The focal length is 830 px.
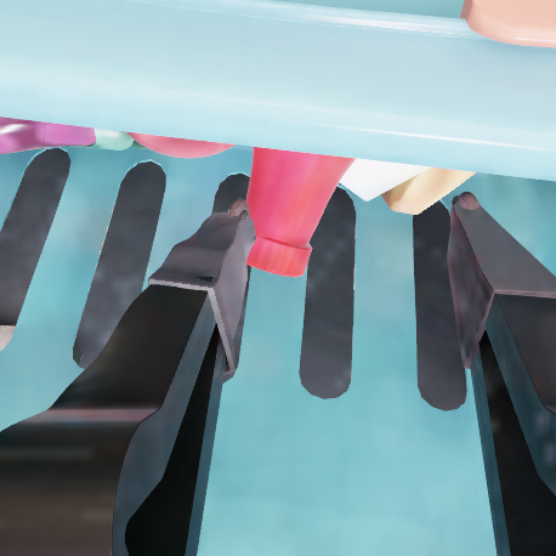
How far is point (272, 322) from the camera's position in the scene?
0.250m

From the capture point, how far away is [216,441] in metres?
0.237

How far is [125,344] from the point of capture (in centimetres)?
12.7

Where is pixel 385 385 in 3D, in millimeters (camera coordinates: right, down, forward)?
(31, 30, 245)

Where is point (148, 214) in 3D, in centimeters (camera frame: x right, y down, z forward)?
(-4.8, -2.5, 31.4)

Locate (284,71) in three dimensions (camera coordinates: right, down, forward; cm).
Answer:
(0.1, -2.0, 7.9)

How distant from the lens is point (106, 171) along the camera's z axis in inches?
10.40

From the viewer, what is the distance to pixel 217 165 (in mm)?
268

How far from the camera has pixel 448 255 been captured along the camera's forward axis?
0.527 feet

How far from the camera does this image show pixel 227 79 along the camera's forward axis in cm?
7.8

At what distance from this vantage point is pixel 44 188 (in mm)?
307

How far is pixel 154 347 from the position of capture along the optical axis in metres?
0.126

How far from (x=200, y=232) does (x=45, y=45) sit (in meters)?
0.077
